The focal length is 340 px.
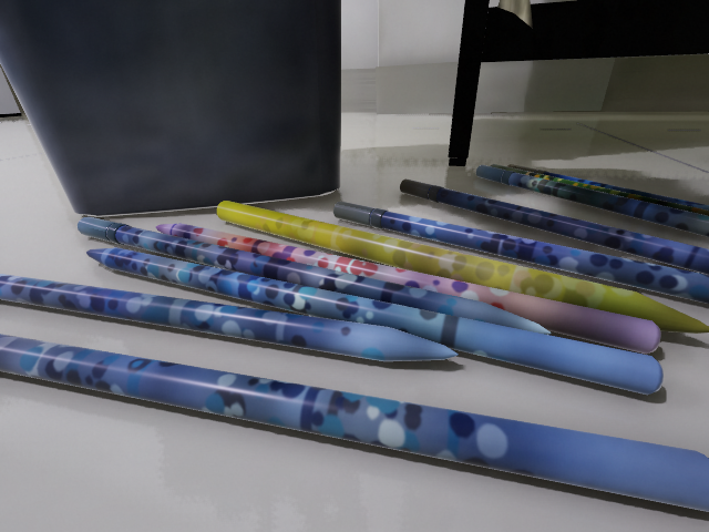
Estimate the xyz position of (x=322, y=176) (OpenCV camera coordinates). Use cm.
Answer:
(-1.8, -5.1, 19.1)

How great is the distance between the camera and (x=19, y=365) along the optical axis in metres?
0.07

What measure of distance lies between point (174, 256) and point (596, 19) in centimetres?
66.0

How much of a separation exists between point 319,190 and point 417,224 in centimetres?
7.7

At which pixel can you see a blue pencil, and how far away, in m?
(688,222), 0.138 m

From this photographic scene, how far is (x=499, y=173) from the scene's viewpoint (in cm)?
21.4

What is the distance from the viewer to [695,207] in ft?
0.47

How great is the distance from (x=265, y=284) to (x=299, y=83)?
4.56 inches

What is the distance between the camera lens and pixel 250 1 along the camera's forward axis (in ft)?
0.47

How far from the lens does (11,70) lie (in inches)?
5.47

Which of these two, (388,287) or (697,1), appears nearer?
(388,287)

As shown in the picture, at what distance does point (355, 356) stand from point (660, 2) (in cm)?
69.3

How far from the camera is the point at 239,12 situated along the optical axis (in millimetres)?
144

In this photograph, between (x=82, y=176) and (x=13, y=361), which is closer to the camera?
(x=13, y=361)

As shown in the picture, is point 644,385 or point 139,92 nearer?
point 644,385

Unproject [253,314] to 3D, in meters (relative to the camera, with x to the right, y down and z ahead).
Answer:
(-0.025, 0.012, 0.084)

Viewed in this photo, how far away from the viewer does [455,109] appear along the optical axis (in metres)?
0.25

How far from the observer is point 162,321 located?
0.09 m
